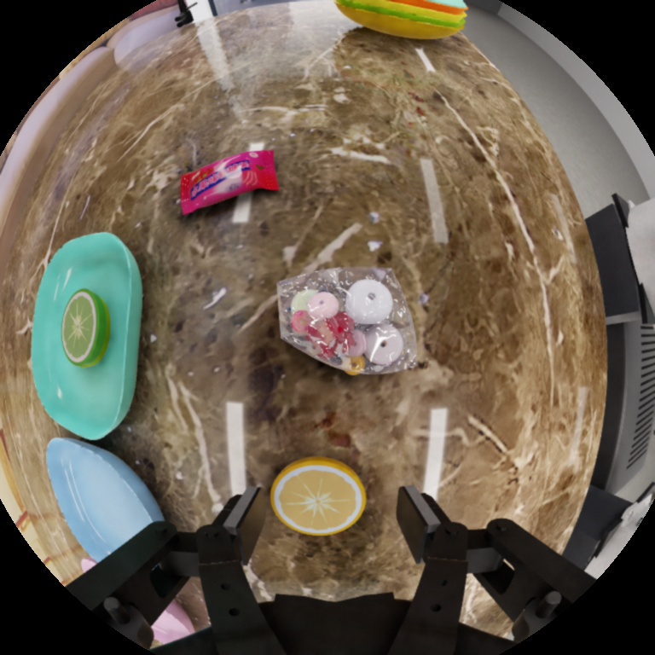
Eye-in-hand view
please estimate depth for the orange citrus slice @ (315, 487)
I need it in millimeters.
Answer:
111
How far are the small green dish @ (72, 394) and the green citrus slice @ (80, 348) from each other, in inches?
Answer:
2.2
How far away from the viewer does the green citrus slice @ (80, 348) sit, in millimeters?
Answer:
106
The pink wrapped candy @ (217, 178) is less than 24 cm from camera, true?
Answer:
yep
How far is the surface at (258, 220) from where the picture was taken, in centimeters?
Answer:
13.4
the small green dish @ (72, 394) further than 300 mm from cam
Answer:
nope
